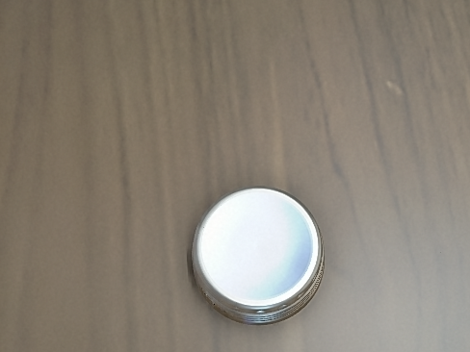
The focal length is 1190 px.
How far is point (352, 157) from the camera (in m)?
0.373
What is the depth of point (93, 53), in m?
0.382
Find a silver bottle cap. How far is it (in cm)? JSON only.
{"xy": [278, 272], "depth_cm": 34.3}
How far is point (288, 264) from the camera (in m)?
0.344
